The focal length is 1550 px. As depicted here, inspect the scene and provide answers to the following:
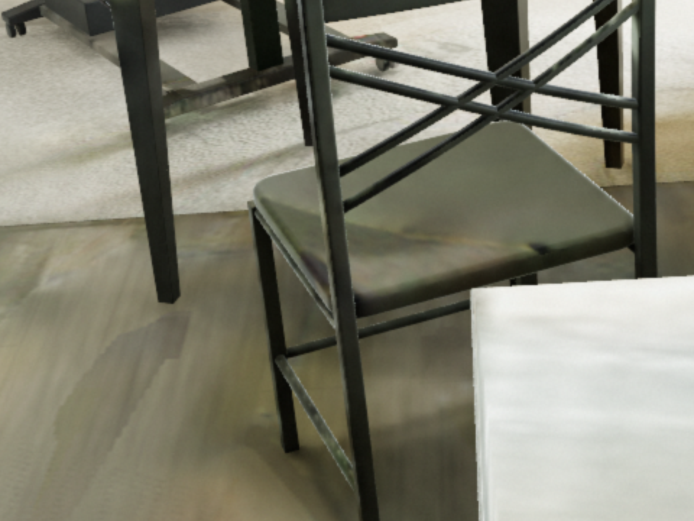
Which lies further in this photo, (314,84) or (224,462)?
(224,462)

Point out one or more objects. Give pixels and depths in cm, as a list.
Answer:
- black chair [485, 230]: 202.5 cm

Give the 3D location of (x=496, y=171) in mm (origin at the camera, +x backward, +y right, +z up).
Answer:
(-2176, 210, 125)

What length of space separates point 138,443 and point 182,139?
1180 mm

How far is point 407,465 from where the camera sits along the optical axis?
2.373 metres

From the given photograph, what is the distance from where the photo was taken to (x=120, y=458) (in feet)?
8.084

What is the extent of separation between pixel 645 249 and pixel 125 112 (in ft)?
6.456

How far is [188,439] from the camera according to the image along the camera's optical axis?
2.491 meters

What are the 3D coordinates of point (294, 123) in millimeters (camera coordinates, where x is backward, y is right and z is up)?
(-3546, -121, 312)

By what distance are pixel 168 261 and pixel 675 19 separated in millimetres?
1674

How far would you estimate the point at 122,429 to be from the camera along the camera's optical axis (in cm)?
253.4

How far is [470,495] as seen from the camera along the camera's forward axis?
2.293 metres

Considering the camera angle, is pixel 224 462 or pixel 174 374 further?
pixel 174 374

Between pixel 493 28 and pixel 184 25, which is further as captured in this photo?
pixel 184 25

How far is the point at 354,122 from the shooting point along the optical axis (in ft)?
11.548

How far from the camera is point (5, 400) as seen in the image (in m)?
2.645

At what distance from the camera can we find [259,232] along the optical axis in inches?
88.32

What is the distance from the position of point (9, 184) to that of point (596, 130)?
184.6 centimetres
